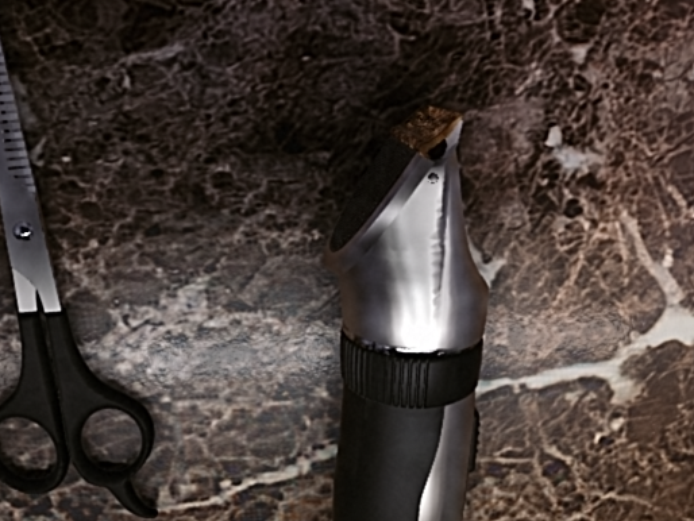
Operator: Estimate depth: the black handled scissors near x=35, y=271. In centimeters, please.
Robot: 19.0
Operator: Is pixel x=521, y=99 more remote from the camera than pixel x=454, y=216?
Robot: yes
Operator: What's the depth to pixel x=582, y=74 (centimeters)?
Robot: 19.0
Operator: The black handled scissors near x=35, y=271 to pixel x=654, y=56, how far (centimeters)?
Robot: 19.2
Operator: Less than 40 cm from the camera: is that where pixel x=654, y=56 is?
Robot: yes
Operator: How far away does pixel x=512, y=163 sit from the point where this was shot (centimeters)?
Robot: 19.5
